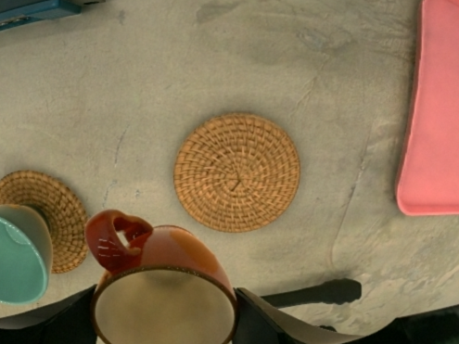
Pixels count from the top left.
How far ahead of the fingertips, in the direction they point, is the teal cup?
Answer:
Around 0.06 m to go.
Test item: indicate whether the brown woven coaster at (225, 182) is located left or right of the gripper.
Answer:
Hmm, right.
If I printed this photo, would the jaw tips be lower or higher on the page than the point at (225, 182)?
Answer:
In the photo, the jaw tips appear lower than the point at (225, 182).
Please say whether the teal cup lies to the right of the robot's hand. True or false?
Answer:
False.
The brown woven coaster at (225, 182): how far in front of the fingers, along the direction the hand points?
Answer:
Estimated 0.10 m.
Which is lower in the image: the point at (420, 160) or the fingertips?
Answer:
The fingertips are lower in the image.
